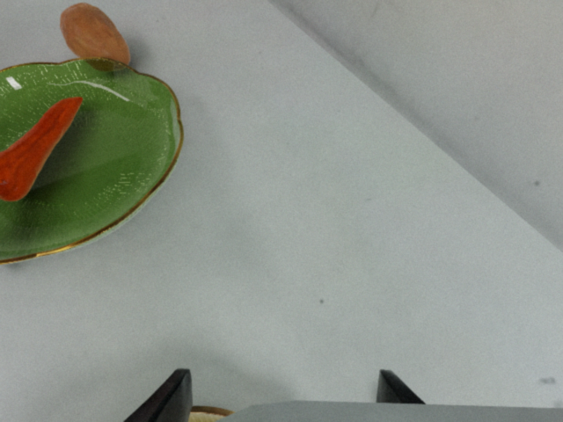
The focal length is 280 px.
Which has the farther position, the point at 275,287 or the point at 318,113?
the point at 318,113

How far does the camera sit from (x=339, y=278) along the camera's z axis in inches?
9.99

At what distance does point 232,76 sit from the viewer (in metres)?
0.383

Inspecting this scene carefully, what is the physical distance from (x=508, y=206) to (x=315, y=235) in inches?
8.47

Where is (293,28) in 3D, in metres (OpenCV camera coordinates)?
(0.019, -0.291, 0.448)

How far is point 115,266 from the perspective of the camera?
24.8 centimetres

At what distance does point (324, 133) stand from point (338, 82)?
10.1cm

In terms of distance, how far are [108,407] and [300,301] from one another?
0.158m

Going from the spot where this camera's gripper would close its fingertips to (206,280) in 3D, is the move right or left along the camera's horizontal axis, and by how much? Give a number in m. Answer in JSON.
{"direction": "left", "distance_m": 0.067}

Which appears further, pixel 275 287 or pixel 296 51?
pixel 296 51

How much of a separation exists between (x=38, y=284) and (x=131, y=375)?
0.377 ft

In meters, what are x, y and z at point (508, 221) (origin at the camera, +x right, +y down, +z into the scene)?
(0.237, 0.011, 0.293)

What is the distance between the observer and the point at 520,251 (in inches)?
10.89

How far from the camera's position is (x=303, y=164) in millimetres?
315

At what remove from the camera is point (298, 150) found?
32.4cm

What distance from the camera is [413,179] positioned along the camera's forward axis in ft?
1.027

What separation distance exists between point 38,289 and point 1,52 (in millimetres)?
362

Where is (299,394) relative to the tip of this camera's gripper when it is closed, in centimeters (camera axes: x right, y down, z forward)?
(1.2, 5.7, 8.0)

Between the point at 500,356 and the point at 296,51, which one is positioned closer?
the point at 500,356

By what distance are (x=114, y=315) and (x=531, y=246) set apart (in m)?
0.392

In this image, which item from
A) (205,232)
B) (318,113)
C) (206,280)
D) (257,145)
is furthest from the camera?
(318,113)

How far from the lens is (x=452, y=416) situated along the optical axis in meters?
0.020

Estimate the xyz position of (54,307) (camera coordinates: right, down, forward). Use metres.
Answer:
(-0.184, 0.078, 0.229)

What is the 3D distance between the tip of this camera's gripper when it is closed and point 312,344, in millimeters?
104

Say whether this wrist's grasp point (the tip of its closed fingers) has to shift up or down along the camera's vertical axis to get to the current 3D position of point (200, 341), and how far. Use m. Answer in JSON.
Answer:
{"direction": "down", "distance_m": 0.024}

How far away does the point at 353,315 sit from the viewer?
0.783 ft

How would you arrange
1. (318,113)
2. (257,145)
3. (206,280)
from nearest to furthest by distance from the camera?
1. (206,280)
2. (257,145)
3. (318,113)
